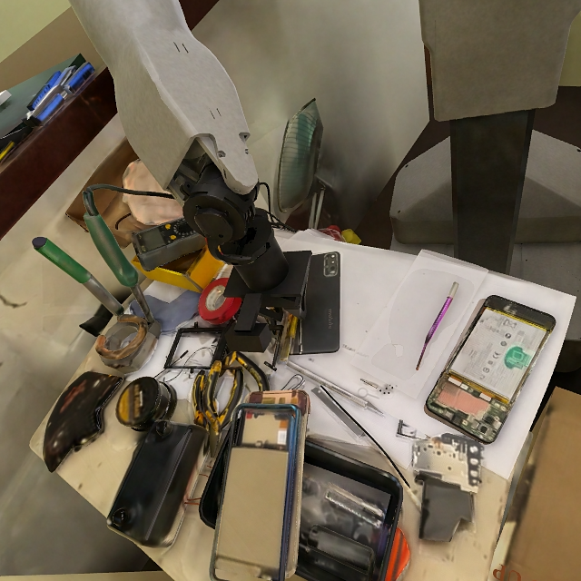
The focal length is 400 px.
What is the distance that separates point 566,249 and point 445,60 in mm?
691

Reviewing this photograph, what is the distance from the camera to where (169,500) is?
44.6cm

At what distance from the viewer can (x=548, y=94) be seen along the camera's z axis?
559 millimetres

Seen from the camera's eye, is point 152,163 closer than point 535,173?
Yes

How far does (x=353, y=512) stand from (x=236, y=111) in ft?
1.34

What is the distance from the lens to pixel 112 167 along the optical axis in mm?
669

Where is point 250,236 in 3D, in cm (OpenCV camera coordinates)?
(-4.6, -6.1, 44.8)

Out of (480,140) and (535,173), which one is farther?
(535,173)

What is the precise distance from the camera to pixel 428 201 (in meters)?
1.04

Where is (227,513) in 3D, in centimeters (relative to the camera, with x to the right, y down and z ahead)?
(-6.2, 22.1, 39.2)

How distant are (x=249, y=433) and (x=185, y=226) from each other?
356 millimetres

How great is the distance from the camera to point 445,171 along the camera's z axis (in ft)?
3.33

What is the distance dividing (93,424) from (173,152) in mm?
425

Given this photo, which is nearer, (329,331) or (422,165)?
(329,331)

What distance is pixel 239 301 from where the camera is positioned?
59.4 centimetres

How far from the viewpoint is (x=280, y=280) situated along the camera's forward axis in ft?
1.52

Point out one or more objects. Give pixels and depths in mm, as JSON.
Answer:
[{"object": "yellow black handled pliers", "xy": [256, 371], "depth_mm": 529}, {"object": "phone screen", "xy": [266, 503], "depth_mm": 381}, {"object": "black phone back cover", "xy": [326, 272], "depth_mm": 586}, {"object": "translucent plastic sheet", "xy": [401, 335], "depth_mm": 485}, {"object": "opened smartphone", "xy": [496, 338], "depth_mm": 448}]

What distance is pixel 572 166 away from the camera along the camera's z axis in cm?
96.7
